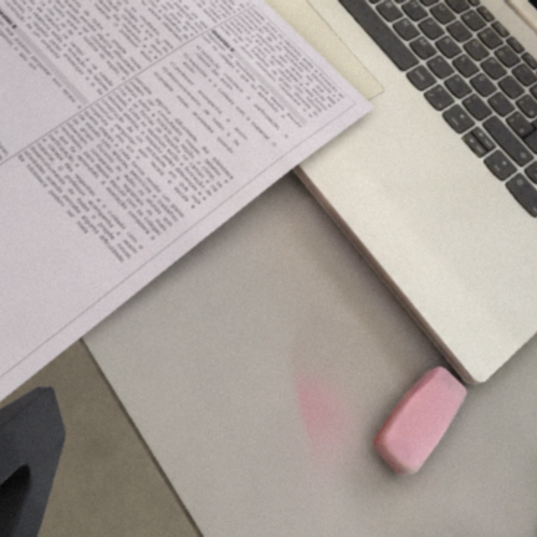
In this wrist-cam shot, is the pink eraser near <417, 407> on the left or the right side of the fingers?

right

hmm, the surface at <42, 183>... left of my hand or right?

left

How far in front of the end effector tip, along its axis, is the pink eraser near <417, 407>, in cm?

15 cm

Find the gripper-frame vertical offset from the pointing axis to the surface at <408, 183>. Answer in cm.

down 6 cm

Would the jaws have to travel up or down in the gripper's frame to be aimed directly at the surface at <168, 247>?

down

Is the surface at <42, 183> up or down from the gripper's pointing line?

down

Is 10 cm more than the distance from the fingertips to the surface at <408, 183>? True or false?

false

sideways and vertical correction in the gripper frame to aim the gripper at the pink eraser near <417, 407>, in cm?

right 6 cm, down 14 cm

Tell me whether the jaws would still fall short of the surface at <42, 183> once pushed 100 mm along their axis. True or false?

true

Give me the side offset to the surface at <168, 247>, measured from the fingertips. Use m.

left 0.07 m

